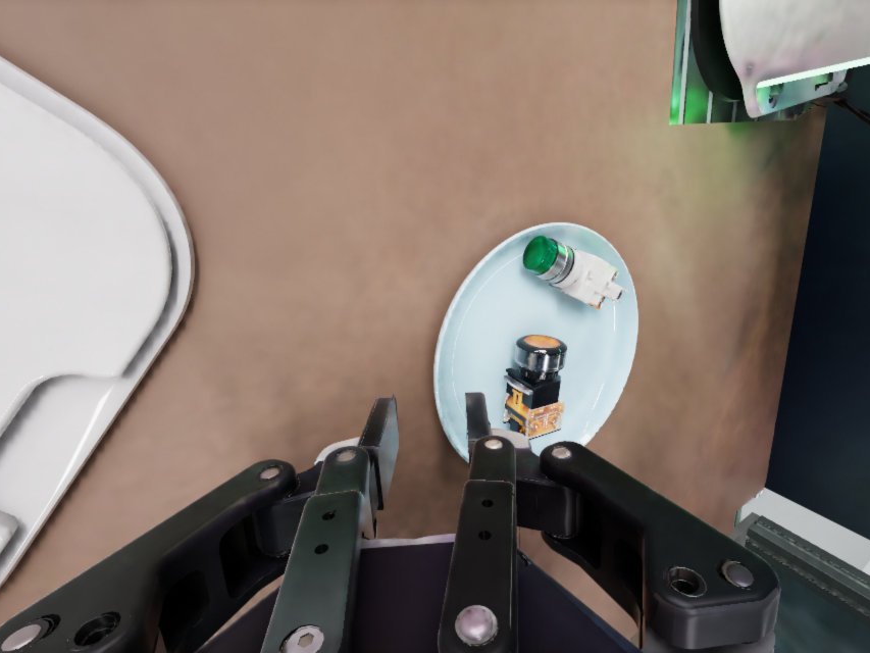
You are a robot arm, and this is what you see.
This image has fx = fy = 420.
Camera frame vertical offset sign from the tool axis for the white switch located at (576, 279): up
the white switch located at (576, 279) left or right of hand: right
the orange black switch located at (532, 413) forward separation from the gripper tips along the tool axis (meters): 0.107
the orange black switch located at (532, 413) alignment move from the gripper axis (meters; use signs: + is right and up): [0.060, -0.053]
